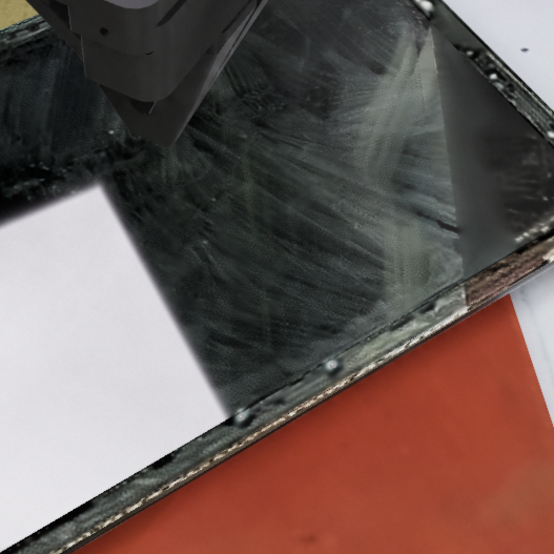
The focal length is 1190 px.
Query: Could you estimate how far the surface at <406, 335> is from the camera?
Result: Approximately 34.9 centimeters
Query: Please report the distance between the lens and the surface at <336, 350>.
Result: Approximately 34.4 centimeters
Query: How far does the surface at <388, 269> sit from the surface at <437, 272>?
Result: Approximately 1.5 centimeters
